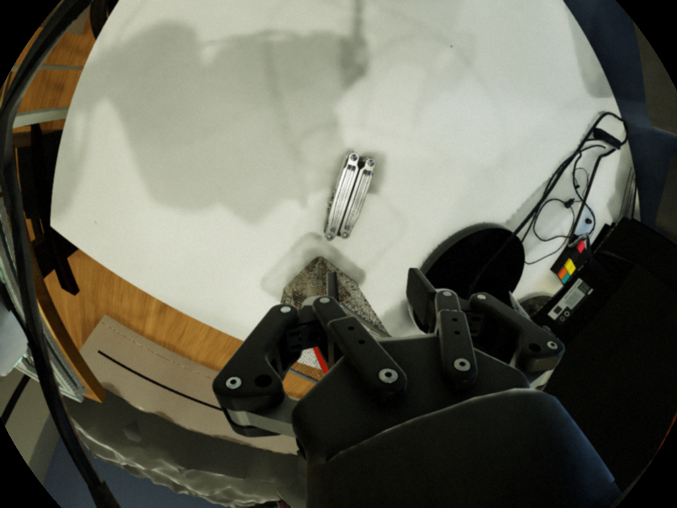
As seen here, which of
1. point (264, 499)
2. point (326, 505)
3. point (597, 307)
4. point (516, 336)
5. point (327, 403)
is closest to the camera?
point (326, 505)

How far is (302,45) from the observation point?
0.635ft

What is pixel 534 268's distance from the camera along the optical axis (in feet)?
1.210

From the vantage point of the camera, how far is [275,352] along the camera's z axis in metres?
0.097

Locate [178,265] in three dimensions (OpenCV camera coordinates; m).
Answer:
(-0.203, 0.015, 0.286)

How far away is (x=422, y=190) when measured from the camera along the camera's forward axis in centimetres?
28.1

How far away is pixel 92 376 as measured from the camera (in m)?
0.361

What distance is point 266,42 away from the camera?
0.187 meters

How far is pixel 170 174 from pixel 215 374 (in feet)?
5.103

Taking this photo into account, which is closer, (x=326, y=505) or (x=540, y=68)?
(x=326, y=505)

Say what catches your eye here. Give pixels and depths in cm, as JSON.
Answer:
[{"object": "black cable", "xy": [605, 276], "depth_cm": 20.1}]

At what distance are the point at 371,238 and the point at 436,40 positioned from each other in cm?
24.5

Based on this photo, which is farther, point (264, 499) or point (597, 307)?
point (264, 499)

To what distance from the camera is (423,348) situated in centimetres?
9.0

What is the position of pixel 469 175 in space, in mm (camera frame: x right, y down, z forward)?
(160, -95, 278)

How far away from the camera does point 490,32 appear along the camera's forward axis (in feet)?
0.623

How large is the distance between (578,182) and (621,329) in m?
0.280

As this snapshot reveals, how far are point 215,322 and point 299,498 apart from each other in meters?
1.455
